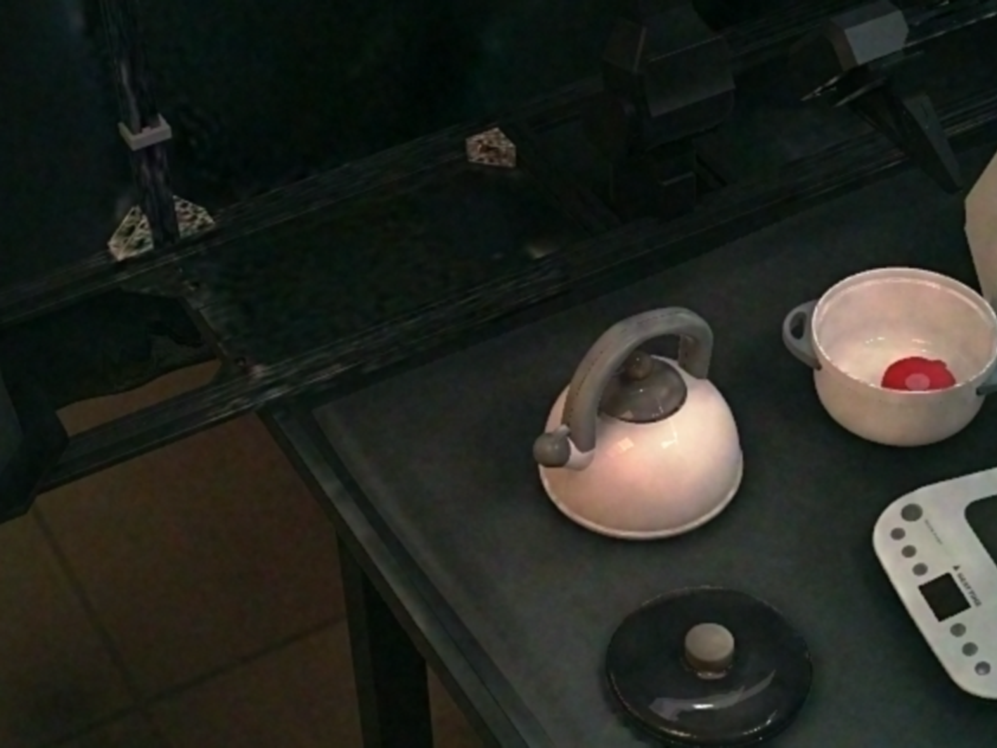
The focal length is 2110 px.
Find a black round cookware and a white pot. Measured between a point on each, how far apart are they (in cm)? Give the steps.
Black round cookware: pixel (729, 674), depth: about 117.0 cm
White pot: pixel (945, 322), depth: about 136.0 cm
Offset in the image plane: about 25.7 cm
Depth offset = 136.0 - 117.0 = 19.0 cm
Distance = sqrt(offset in the image plane^2 + depth offset^2) = sqrt(25.7^2 + 19.0^2) = 32.0 cm
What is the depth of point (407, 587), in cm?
125.0
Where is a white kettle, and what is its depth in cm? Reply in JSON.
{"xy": [636, 501], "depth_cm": 124.7}
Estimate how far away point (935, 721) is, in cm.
116.3
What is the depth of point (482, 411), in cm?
135.6
